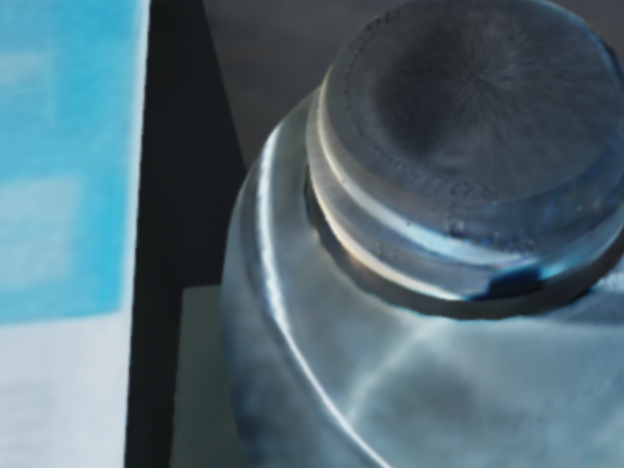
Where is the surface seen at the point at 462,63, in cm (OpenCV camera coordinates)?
(3.4, -3.8, 23.0)

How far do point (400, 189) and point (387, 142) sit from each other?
0.012 m

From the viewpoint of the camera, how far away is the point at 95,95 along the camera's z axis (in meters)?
0.260

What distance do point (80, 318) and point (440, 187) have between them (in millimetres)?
79

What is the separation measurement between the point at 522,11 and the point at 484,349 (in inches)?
3.15

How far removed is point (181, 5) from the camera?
2.269ft

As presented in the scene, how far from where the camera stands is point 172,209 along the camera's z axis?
611mm

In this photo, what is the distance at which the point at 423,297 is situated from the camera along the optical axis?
231 millimetres

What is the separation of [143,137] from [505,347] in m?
0.363

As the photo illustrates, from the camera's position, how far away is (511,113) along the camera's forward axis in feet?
0.720

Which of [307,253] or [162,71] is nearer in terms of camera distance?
[307,253]

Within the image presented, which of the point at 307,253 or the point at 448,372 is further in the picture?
the point at 307,253

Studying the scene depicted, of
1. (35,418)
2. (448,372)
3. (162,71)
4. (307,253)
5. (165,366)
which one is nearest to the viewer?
(35,418)

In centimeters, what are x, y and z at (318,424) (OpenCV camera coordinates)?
(0.2, 4.5, 24.6)

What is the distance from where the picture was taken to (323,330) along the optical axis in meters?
0.239

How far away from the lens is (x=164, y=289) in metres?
0.575

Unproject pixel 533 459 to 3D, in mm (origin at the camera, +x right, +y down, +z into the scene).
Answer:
(50, 51, 231)

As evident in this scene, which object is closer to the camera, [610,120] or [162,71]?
[610,120]

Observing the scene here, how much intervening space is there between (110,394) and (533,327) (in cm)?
9.1

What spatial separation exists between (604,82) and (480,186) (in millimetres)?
41

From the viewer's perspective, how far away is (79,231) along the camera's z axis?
234 mm

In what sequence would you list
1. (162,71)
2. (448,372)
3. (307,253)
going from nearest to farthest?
(448,372), (307,253), (162,71)

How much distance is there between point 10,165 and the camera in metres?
0.248
